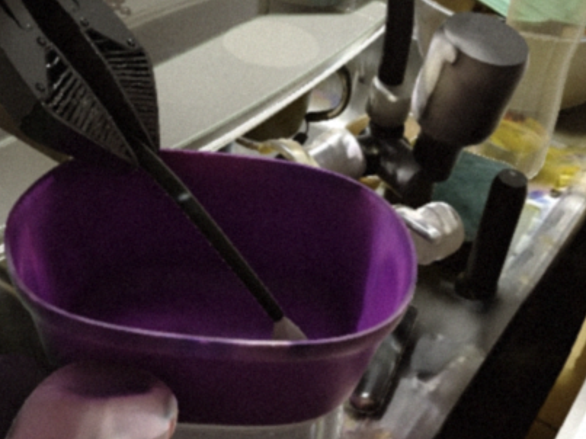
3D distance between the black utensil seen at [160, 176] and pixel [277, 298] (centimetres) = 11
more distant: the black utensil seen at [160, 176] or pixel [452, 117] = pixel [452, 117]
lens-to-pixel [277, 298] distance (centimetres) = 50
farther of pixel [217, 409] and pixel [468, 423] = pixel [468, 423]
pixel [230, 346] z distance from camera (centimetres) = 36
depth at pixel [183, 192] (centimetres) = 43
